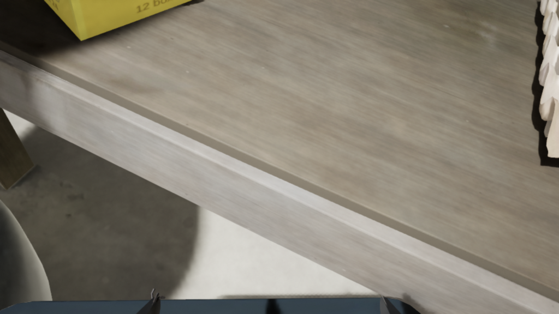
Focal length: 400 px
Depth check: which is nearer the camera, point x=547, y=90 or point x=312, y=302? point x=312, y=302
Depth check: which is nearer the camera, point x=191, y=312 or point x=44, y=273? point x=191, y=312
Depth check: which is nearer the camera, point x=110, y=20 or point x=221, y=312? point x=221, y=312
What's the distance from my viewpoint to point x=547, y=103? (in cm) around 31.9 centimeters
